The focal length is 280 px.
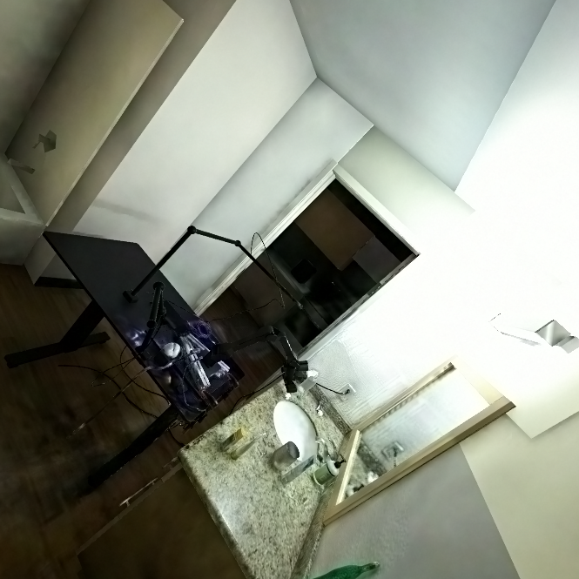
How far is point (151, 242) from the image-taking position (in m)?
2.359

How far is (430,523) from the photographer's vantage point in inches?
28.48

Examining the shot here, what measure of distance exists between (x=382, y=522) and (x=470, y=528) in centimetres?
32.2

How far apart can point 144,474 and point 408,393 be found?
1.654 m

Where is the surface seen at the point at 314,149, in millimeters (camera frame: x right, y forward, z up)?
(185, 2099, 1049)

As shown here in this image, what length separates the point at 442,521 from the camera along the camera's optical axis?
2.298ft

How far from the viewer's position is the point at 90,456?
1480 millimetres

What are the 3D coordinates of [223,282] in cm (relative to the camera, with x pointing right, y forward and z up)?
(-56.1, 233.5, 5.9)

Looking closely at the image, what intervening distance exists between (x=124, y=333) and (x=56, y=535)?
2.971ft

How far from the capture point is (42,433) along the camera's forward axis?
140.0 cm

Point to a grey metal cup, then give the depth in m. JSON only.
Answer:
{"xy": [292, 451], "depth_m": 1.273}

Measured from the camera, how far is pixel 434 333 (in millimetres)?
1767

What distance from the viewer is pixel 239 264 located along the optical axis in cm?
227.4

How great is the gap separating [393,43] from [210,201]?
1687 mm

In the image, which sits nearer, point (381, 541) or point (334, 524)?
point (381, 541)

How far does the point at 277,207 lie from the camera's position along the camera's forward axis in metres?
2.188

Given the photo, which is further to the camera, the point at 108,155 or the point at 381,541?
the point at 108,155

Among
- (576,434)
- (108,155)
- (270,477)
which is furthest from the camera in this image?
(108,155)
